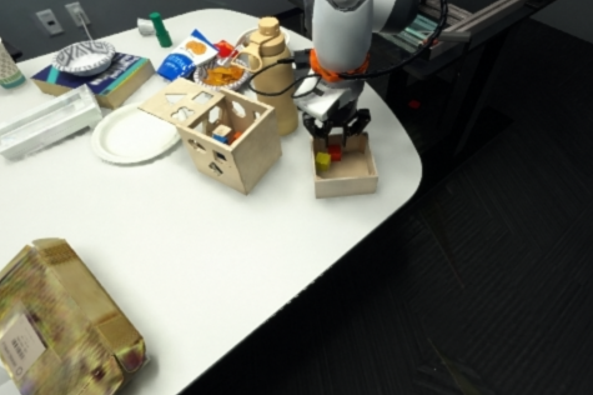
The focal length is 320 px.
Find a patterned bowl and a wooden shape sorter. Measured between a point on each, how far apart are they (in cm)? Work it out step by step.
Patterned bowl: at (75, 55), depth ≈ 89.9 cm
Wooden shape sorter: at (256, 140), depth ≈ 64.3 cm
Difference across the image ≈ 62.8 cm
Depth difference = 89.9 - 64.3 = 25.6 cm
Distance = √(difference across the image² + depth difference²) = √(62.8² + 25.6²) = 67.8 cm
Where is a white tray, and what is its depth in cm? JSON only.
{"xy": [54, 128], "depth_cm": 75.4}
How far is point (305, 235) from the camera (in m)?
0.640
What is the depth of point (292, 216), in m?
0.665
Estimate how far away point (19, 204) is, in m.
0.677
